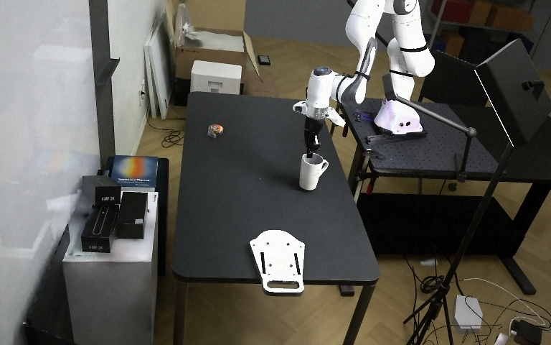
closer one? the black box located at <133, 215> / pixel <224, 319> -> the black box located at <133, 215>
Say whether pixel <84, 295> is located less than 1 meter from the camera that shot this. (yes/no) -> no
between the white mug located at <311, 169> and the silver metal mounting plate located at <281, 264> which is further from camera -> the white mug
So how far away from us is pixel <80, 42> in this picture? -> 1.91 meters
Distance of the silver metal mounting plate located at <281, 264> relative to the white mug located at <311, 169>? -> 0.45 meters
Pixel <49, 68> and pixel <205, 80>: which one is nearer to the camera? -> pixel <49, 68>
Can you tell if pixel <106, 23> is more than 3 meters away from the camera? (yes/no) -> no
